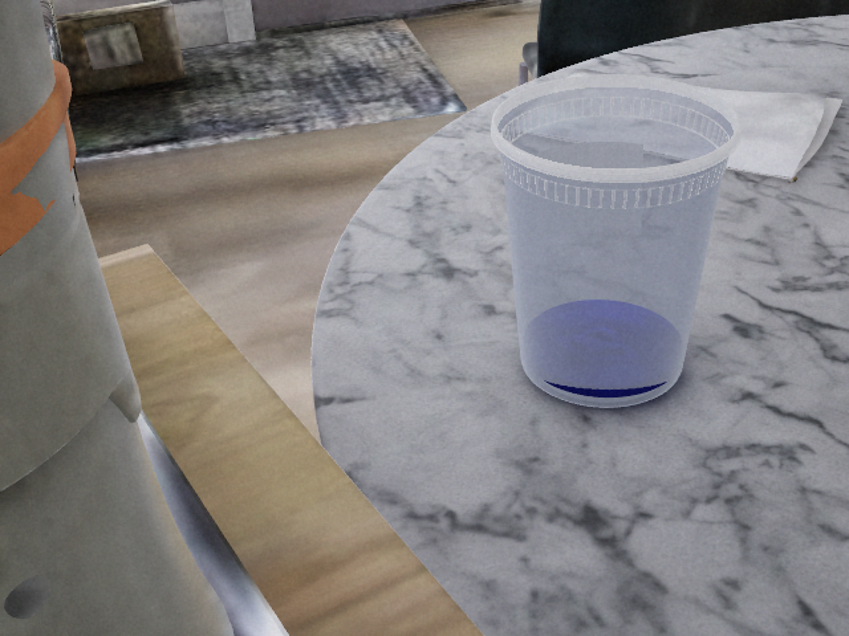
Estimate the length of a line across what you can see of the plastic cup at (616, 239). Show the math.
Real size: about 9.7 cm
Edges: (507, 212), (704, 262)
Size in the image = sqrt((704 - 507)^2 + (262 - 212)^2) = 203 px
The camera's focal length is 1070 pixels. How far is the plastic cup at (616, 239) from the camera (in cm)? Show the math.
Distance = focal length * real size / size in the image = 1070 * 9.7 / 203 = 51.1 cm
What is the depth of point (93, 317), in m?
0.217
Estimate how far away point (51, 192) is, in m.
0.202
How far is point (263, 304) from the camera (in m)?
2.080
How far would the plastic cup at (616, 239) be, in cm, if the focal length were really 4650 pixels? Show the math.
Distance = focal length * real size / size in the image = 4650 * 9.7 / 203 = 222.2 cm
